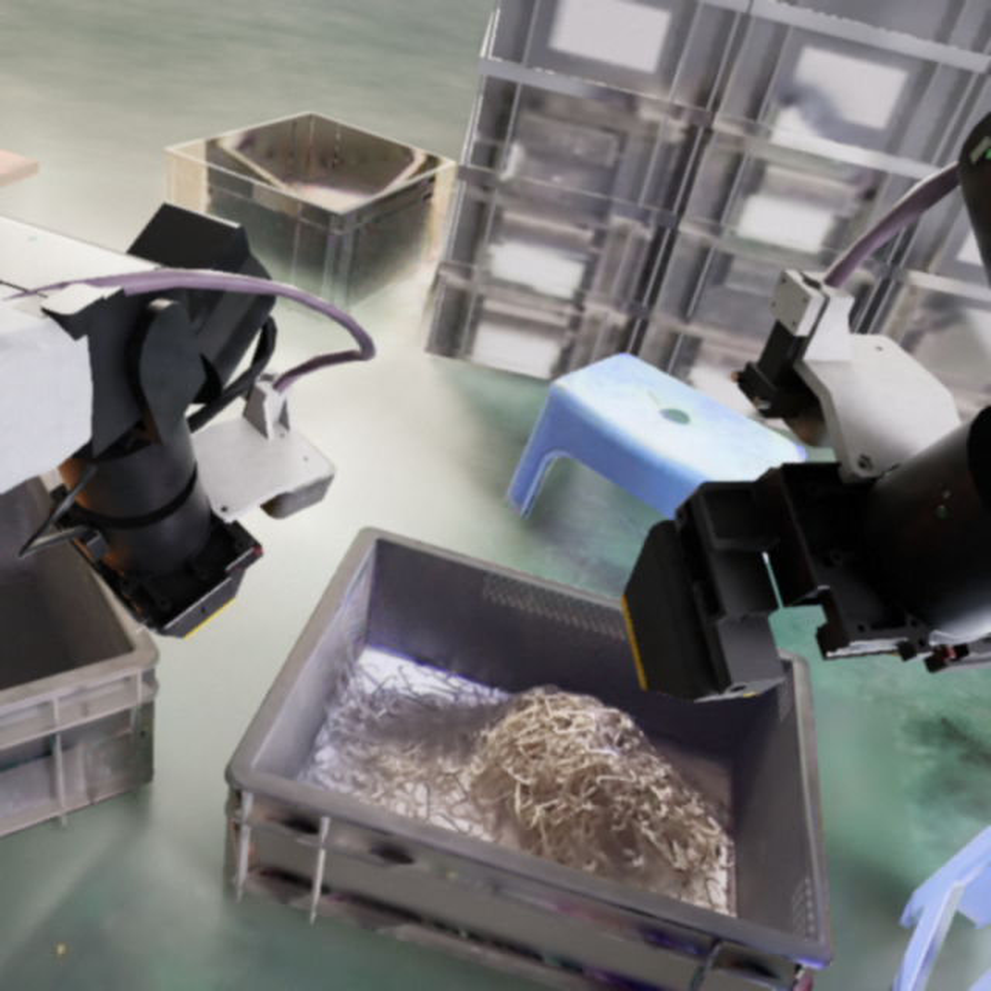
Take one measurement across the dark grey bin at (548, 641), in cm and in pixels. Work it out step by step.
Physical size ≈ 33.0 cm
Edge pixels: (261, 701), (825, 869)
Size in pixels = sqrt((825 - 261)^2 + (869 - 701)^2) = 588 px
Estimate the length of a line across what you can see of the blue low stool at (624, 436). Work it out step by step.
Physical size ≈ 23.8 cm
Edge pixels: (531, 435), (784, 438)
Size in pixels = sqrt((784 - 531)^2 + (438 - 435)^2) = 253 px
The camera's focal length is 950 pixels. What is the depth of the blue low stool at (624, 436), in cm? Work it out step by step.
Depth = focal length * physical size / size in pixels = 950 * 23.8 / 253 = 89.4 cm
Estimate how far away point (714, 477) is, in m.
0.805
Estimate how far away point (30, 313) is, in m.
0.285
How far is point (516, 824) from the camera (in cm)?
61.5
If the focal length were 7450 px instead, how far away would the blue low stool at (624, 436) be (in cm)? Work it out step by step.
Depth = focal length * physical size / size in pixels = 7450 * 23.8 / 253 = 700.8 cm
